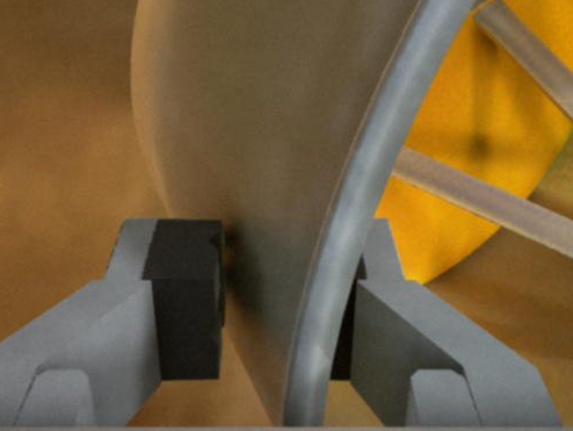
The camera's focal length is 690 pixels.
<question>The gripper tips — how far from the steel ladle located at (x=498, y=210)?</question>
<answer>Roughly 9.1 cm.</answer>
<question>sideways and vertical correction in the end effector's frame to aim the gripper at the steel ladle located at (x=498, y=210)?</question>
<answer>6.1 cm to the right, then 3.1 cm down.</answer>
